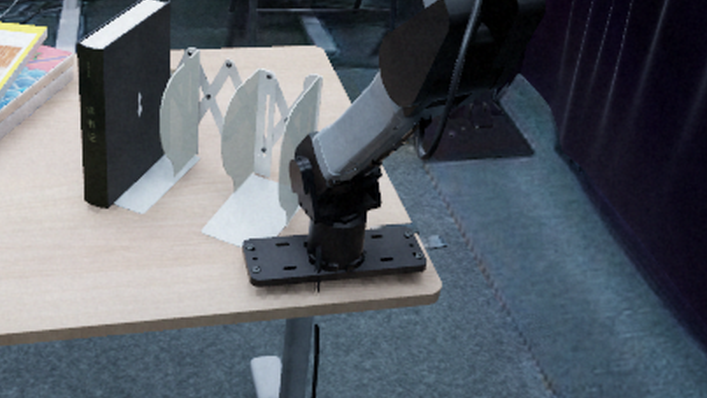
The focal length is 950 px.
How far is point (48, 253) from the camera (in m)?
1.055
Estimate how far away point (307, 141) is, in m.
0.997
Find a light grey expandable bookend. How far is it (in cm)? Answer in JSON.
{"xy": [262, 216], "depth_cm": 113.8}
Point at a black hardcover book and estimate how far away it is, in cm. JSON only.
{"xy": [118, 156], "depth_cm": 111.7}
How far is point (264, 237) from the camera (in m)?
1.074
